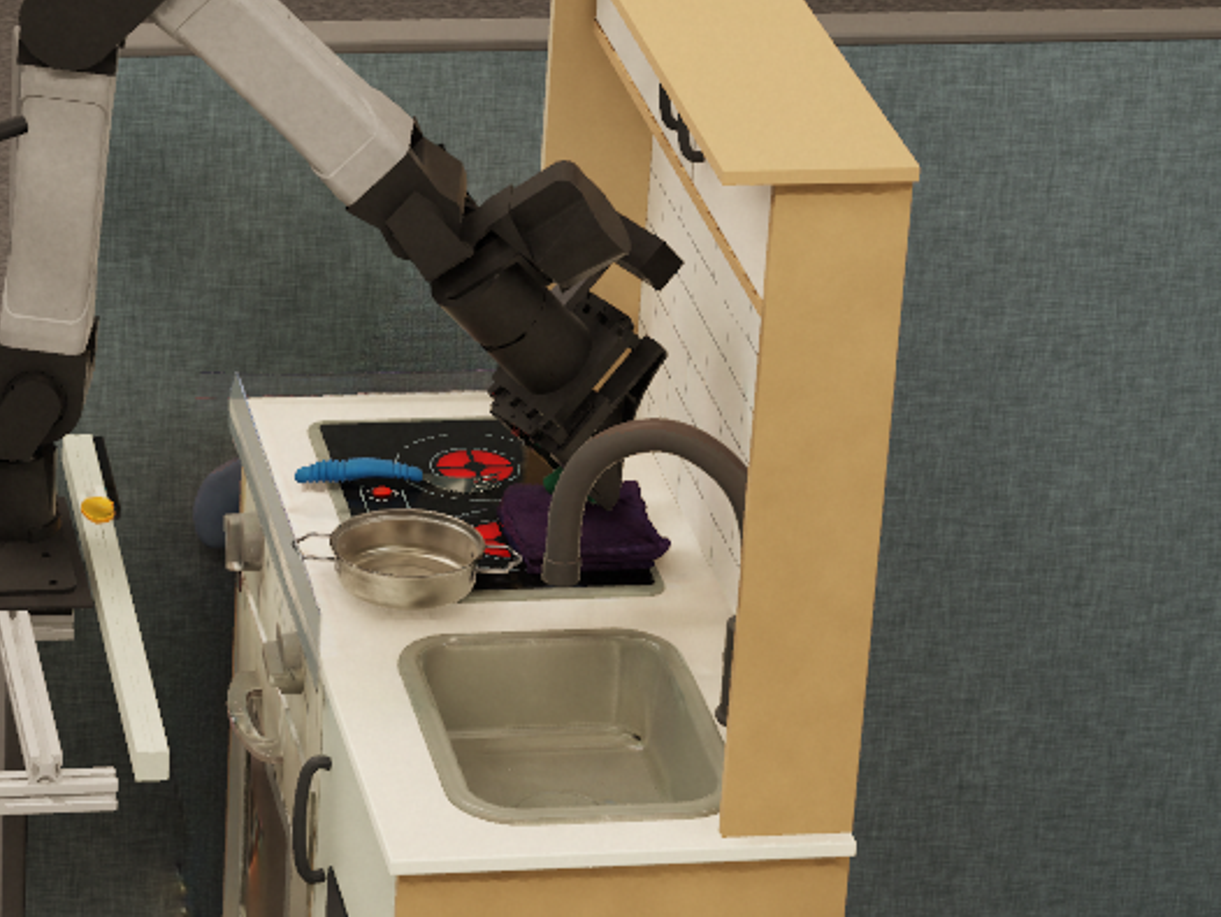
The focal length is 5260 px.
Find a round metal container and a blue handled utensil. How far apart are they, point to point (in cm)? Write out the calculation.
Round metal container: pixel (430, 544), depth ~ 344.8 cm
Blue handled utensil: pixel (319, 474), depth ~ 353.7 cm
Difference across the image ~ 8.5 cm
Depth difference = 353.7 - 344.8 = 8.9 cm
Distance = sqrt(difference across the image**2 + depth difference**2) = sqrt(8.5**2 + 8.9**2) = 12.3 cm
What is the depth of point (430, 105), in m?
3.700
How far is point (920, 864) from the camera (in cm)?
402.0
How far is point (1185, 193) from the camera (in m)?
3.823
